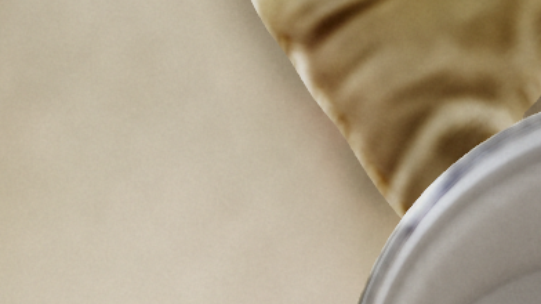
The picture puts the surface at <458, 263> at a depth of 0.543 meters.
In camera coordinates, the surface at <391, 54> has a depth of 0.657 meters.
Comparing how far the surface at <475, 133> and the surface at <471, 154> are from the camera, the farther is the surface at <475, 133>.
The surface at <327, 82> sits 0.662 meters from the camera.
